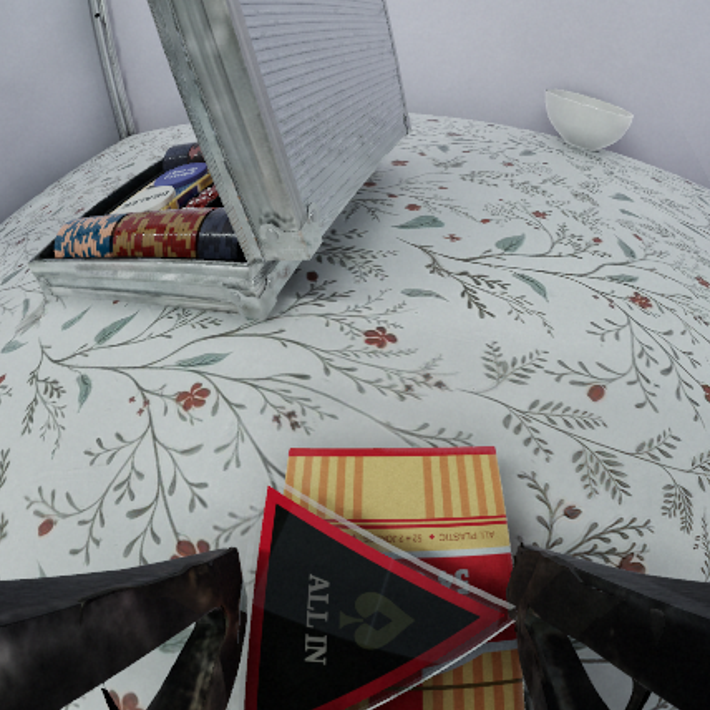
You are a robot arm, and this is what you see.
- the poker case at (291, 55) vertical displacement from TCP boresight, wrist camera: 164 millimetres up.
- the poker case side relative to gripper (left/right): Left.
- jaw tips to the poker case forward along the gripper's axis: 63 millimetres.
